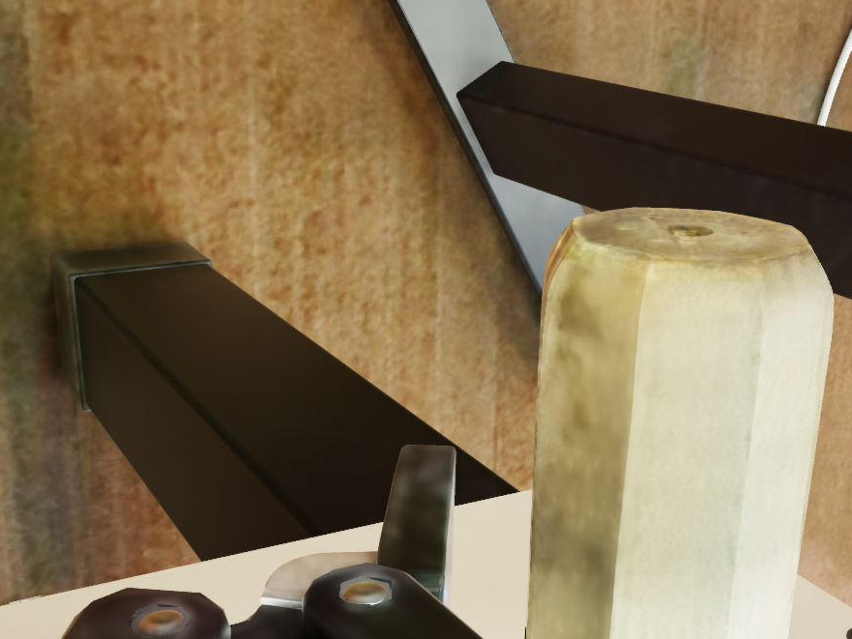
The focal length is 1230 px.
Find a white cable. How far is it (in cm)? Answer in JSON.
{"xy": [843, 57], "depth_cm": 123.4}
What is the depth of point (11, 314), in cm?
91.7
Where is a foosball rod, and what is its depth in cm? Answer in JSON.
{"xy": [625, 471], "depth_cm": 14.5}
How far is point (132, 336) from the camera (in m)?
0.748
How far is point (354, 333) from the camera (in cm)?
106.7
